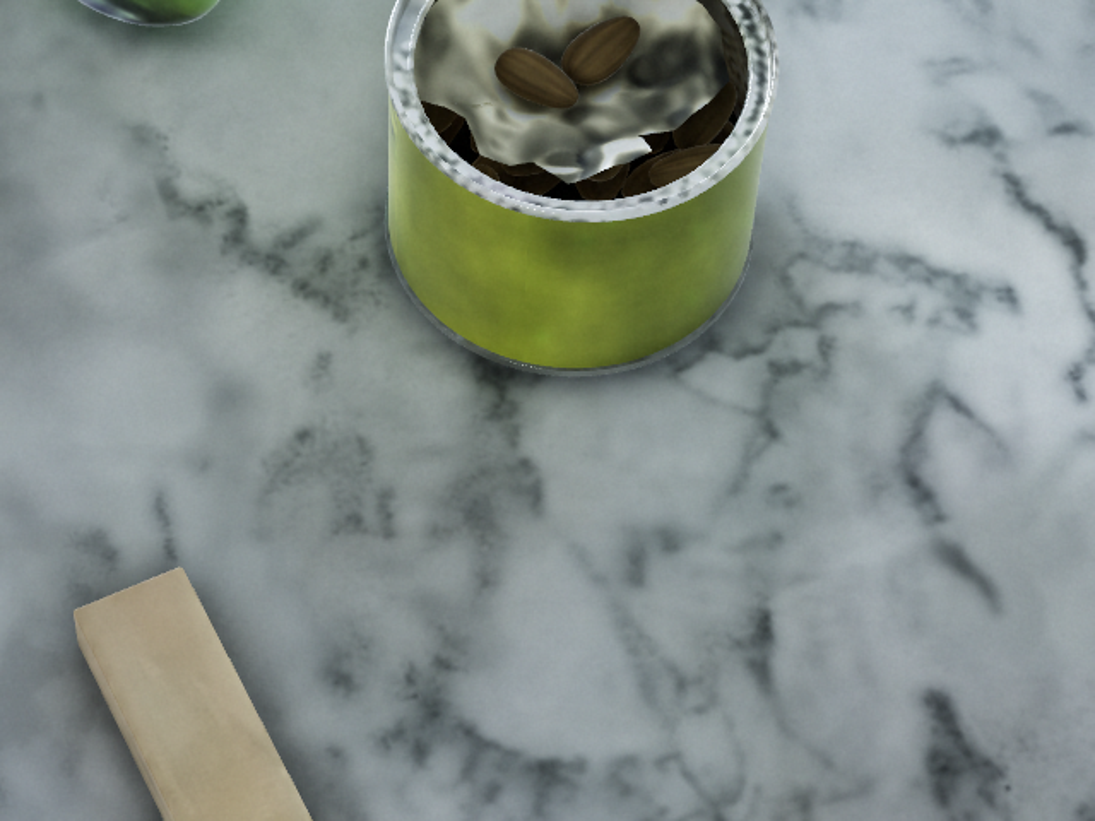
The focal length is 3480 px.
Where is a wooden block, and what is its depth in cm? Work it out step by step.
Position in the image: (142, 631)
Edges: (128, 748), (244, 689)
Size in the image = sqrt((244 - 128)**2 + (748 - 689)**2) = 130 px
Actual size ~ 2.7 cm
Distance = focal length * actual size / size in the image = 3480 * 2.7 / 130 = 72.3 cm
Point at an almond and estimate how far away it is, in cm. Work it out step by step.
Position in the image: (609, 52)
Edges: (584, 30), (621, 67)
Size in the image = sqrt((621 - 584)**2 + (67 - 30)**2) = 52 px
Actual size ~ 1.2 cm
Distance = focal length * actual size / size in the image = 3480 * 1.2 / 52 = 80.3 cm
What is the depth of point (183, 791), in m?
0.694
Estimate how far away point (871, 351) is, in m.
0.775
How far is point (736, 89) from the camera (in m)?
0.778
